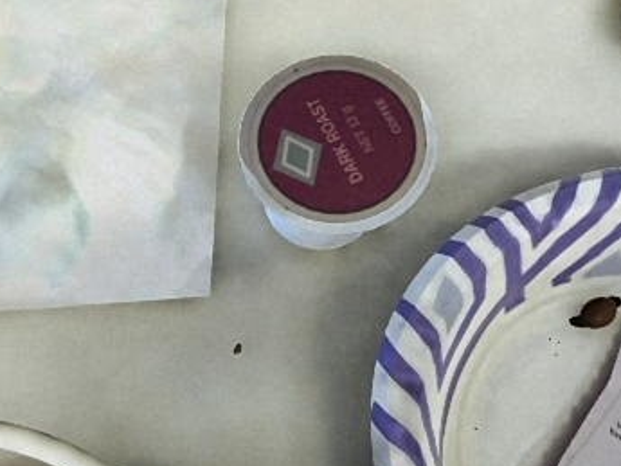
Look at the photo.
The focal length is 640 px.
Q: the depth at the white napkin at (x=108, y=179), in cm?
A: 20.6 cm
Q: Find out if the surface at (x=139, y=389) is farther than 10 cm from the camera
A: yes
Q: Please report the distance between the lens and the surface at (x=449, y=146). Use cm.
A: 22.4 cm
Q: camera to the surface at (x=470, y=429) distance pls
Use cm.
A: 19.8 cm
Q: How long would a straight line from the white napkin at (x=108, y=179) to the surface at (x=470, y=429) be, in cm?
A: 13.5 cm
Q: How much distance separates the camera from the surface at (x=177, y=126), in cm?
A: 21.3 cm
